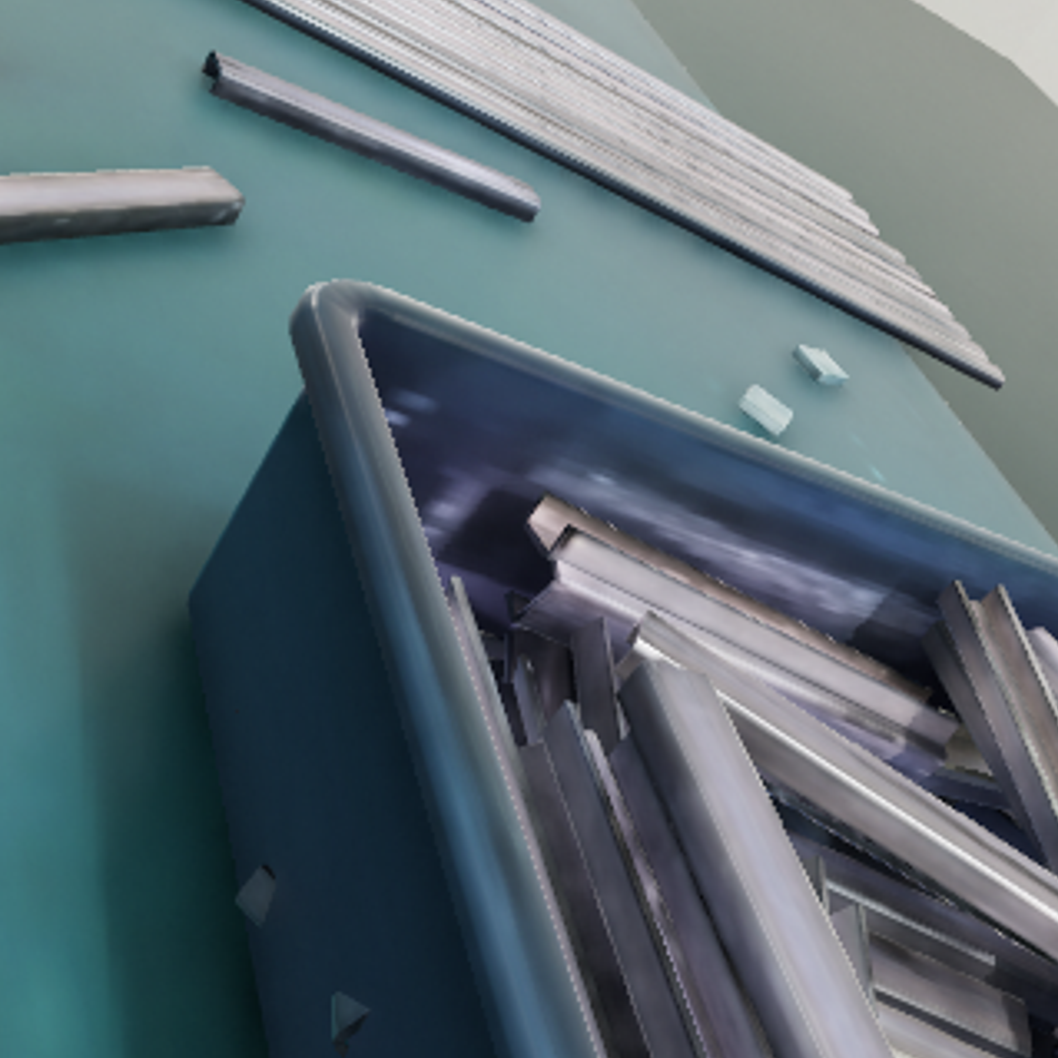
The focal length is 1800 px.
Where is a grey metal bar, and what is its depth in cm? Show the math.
Pixel: (452, 174)
Edges: (202, 68), (540, 210)
Span in the image = sqrt((540 - 202)^2 + (210 - 68)^2) = 367 px
Actual span: about 7.8 cm
Distance = focal length * actual span / span in the image = 1800 * 7.8 / 367 = 38.3 cm
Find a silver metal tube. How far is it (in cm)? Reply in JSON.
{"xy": [684, 747], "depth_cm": 17.5}
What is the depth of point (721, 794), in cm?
17.2
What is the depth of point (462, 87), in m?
0.44
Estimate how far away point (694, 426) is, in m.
0.24
